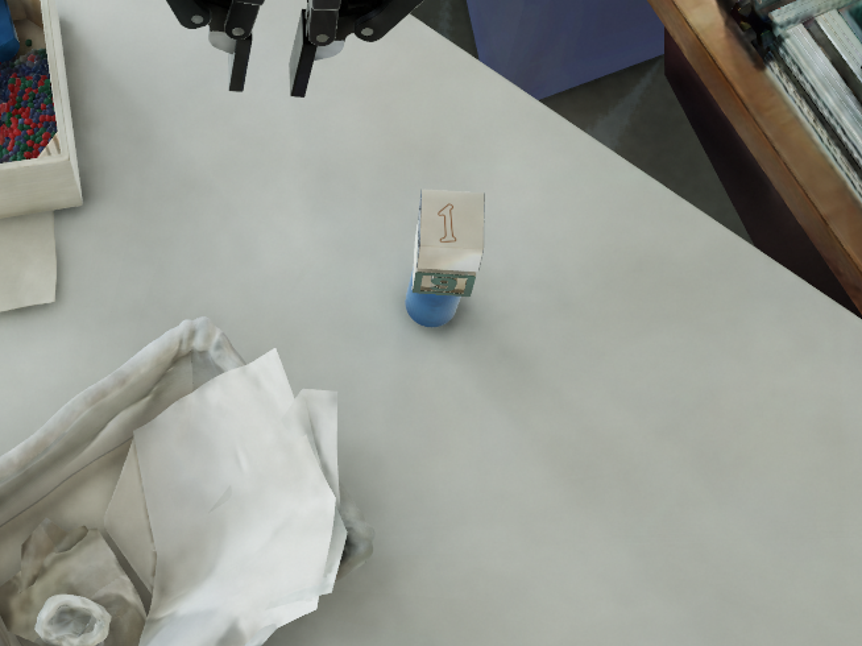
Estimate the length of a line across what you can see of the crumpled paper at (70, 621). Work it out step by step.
Physical size ≈ 5.3 cm
Opposite edges: (37, 643), (131, 584)
Apparent size = √((131 − 37)² + (643 − 584)²) = 111 px
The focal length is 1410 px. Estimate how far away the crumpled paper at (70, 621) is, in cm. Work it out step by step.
Distance = focal length × physical size ÷ apparent size = 1410 × 5.3 ÷ 111 = 67.3 cm
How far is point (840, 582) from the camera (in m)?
0.716
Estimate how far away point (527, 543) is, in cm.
72.8
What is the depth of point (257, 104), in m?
0.834
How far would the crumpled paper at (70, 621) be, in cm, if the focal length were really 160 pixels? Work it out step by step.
Distance = focal length × physical size ÷ apparent size = 160 × 5.3 ÷ 111 = 7.6 cm
